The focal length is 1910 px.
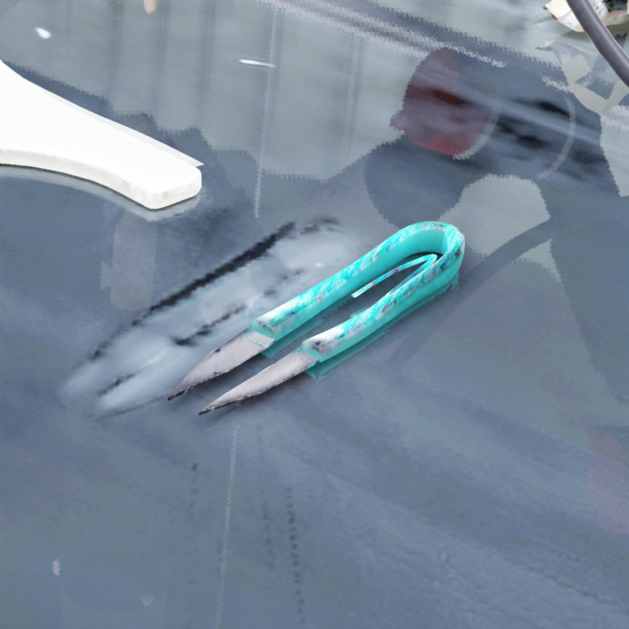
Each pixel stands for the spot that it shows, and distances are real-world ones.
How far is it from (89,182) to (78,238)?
0.106 feet

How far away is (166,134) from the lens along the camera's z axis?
560mm

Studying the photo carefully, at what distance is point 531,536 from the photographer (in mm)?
408

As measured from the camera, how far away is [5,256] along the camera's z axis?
0.489 m

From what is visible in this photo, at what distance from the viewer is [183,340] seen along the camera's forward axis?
46.2cm

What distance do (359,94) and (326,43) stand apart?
0.040 metres

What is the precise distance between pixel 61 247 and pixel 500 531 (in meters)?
0.151

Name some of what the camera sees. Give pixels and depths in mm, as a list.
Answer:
- teal thread snips (319, 294): 475 mm

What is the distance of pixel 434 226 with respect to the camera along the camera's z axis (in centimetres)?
50.7

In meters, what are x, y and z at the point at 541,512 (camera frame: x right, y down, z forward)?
(0.049, 0.043, 0.416)

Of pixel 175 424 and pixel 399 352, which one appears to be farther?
pixel 399 352

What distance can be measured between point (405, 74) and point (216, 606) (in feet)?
0.914

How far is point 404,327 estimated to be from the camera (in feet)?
1.569

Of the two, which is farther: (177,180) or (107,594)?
(177,180)

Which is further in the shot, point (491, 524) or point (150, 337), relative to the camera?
point (150, 337)

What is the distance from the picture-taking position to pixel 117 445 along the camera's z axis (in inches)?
16.60

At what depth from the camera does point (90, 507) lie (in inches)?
15.80

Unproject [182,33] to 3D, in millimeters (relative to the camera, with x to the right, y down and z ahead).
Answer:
(-43, -92, 627)
